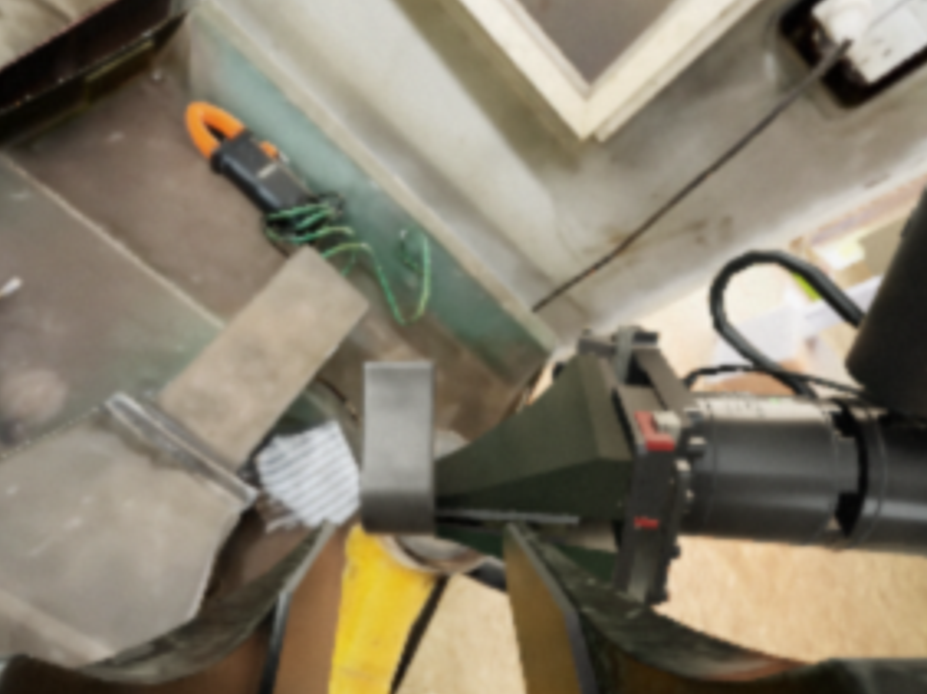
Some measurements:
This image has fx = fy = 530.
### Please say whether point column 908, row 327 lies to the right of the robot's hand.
Yep

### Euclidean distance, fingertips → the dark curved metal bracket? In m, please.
About 0.014 meters

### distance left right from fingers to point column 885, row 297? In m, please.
0.145 meters to the right

